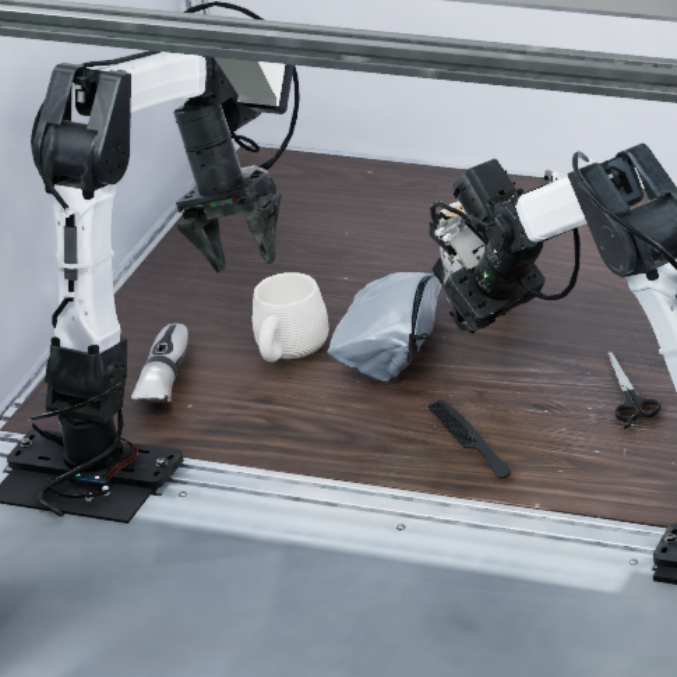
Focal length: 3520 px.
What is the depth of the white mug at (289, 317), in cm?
446.1
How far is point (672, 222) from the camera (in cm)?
370.5
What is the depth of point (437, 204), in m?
4.085
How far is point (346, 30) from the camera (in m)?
3.299
